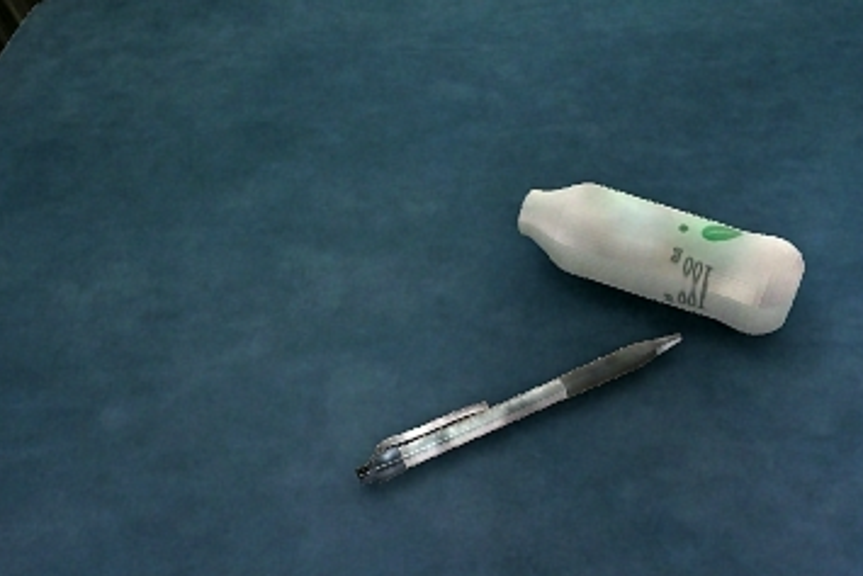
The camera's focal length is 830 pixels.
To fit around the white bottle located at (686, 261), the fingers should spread 3.7 cm.
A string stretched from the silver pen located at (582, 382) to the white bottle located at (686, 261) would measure 6.4 cm.
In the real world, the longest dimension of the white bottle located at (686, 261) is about 11.3 cm.
